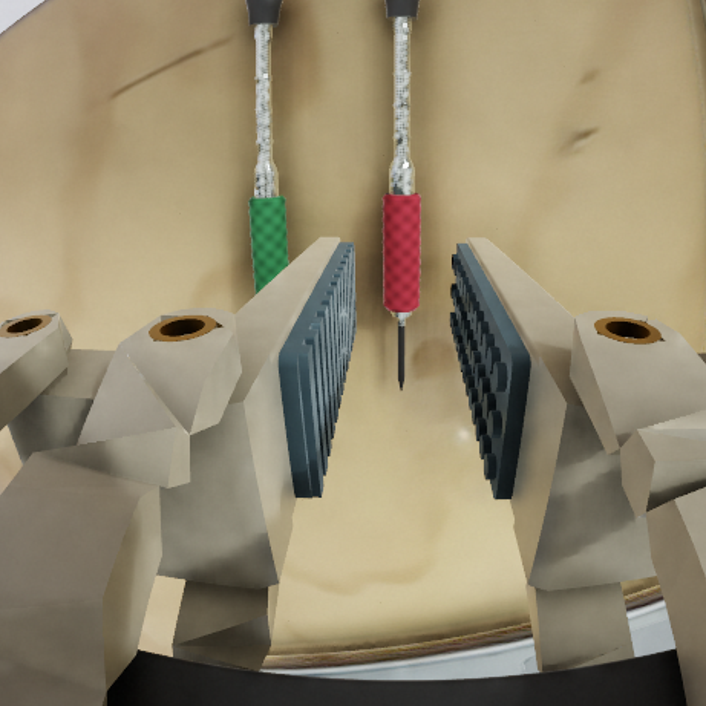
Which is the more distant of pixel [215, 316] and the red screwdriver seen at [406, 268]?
The red screwdriver seen at [406, 268].

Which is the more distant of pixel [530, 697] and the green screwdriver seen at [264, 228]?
The green screwdriver seen at [264, 228].

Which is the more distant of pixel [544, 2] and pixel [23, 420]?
Pixel [544, 2].

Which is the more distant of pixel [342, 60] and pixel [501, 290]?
Pixel [342, 60].

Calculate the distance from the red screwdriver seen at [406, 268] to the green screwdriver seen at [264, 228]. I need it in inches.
Around 1.5 inches.

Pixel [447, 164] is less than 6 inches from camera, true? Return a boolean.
True

